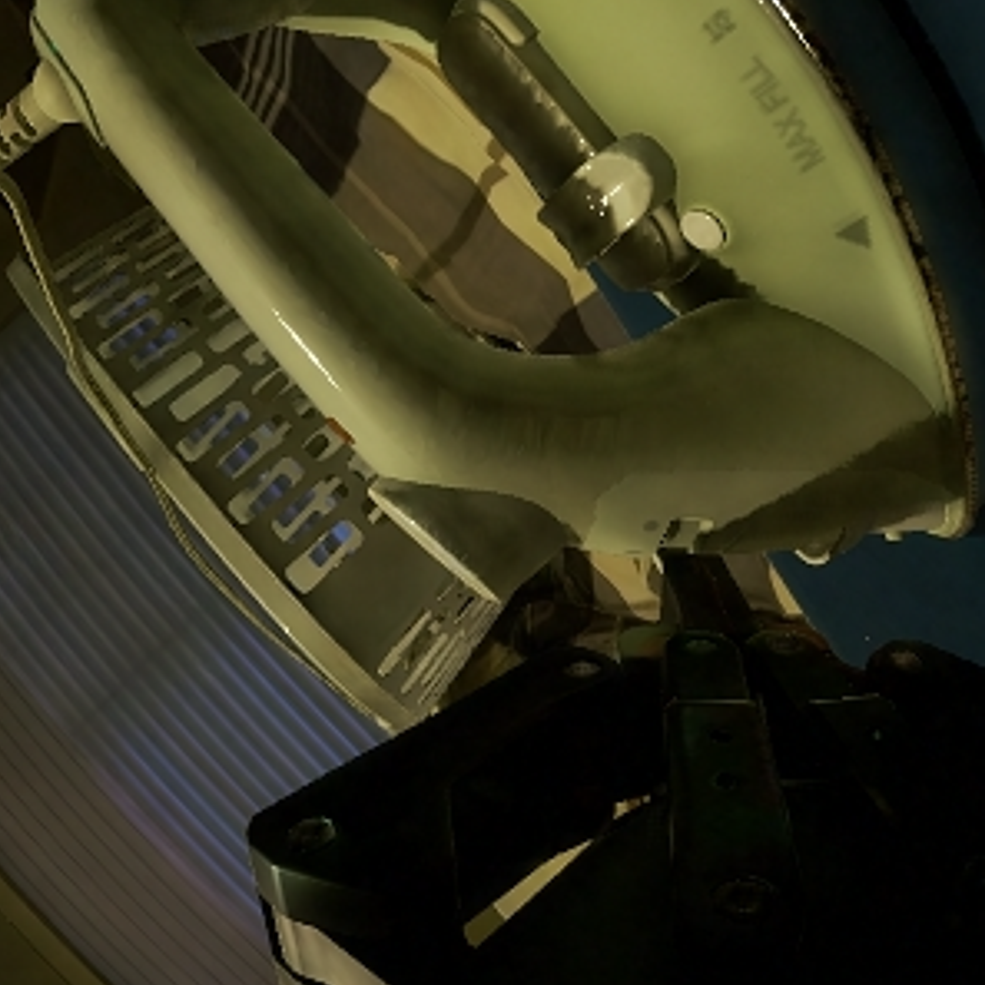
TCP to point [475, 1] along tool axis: 2.2cm
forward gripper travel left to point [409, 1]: 4.1cm
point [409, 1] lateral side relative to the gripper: Left
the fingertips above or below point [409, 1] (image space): Below
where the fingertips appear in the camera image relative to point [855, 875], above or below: Above
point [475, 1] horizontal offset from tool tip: Left by 4.2cm
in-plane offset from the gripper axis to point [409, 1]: Left by 5.8cm and up by 12.5cm
